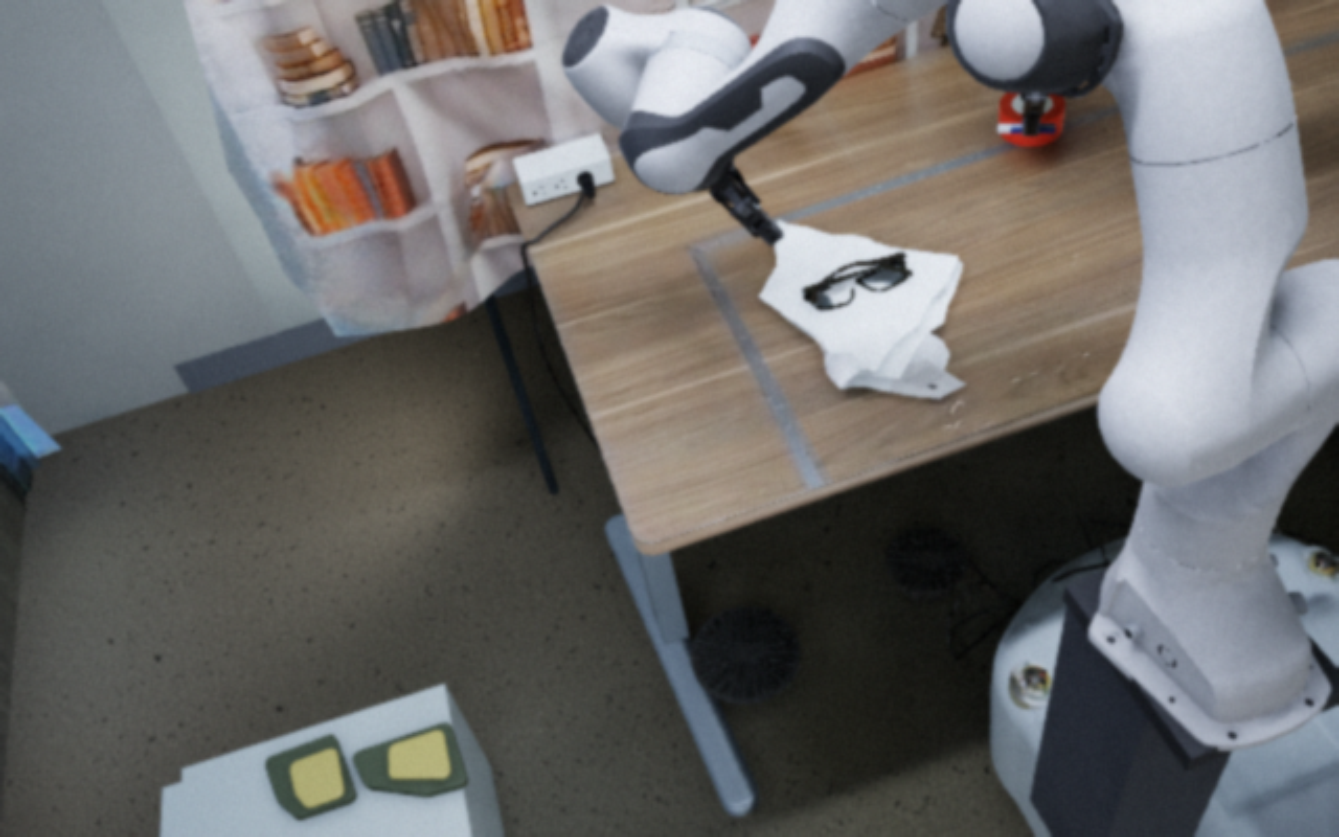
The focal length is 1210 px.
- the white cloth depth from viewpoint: 1.47 meters
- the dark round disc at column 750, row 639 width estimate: 0.20 meters
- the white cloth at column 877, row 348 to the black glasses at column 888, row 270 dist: 0.15 meters
